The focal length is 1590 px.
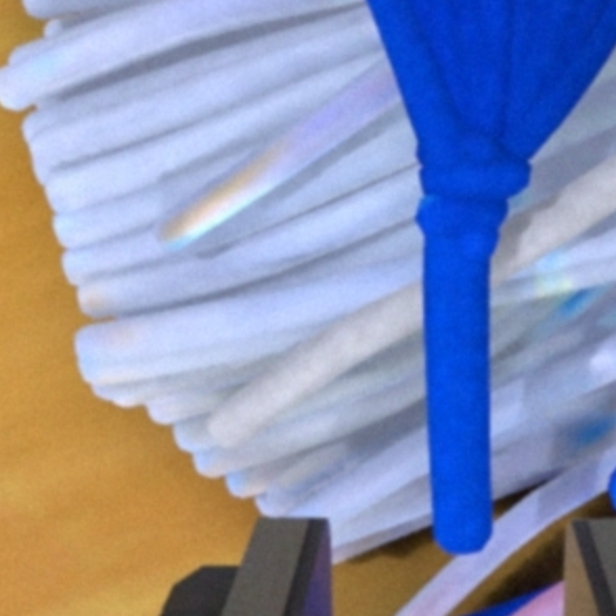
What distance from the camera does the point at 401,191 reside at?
196 millimetres

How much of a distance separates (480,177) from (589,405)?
0.184 feet

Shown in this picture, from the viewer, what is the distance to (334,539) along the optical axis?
23.2cm

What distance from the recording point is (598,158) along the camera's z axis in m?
0.196

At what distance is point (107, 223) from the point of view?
20.0 centimetres

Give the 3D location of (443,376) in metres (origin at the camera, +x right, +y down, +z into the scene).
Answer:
(0.016, 0.008, 0.192)

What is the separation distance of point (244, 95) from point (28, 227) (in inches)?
2.30

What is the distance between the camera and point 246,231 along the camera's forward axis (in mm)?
200

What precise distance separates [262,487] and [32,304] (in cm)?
4.7

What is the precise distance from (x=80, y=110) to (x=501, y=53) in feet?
0.185

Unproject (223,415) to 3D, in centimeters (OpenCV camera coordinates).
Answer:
(-1.0, 1.3, 19.7)

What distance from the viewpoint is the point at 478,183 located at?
0.182m

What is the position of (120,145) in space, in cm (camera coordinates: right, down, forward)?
(-2.3, -2.0, 20.1)

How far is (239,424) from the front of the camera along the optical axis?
0.646ft

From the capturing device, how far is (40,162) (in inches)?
7.93

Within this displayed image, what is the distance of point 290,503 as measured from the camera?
232mm
